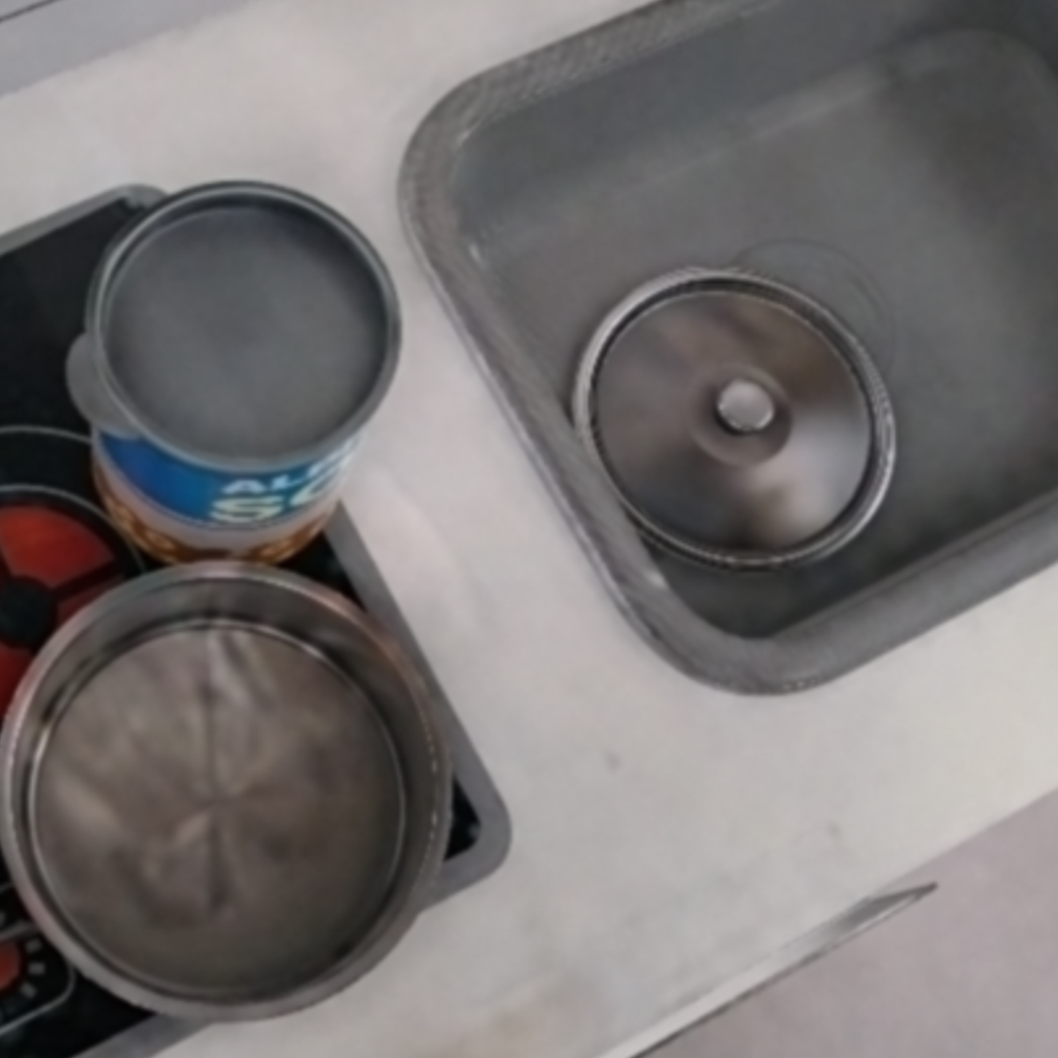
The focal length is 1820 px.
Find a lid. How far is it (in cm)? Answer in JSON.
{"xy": [773, 479], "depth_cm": 52.5}
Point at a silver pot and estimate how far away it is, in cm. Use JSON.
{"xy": [261, 865], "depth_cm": 41.0}
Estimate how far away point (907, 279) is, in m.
0.557
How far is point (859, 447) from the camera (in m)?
0.534
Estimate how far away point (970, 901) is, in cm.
111.4
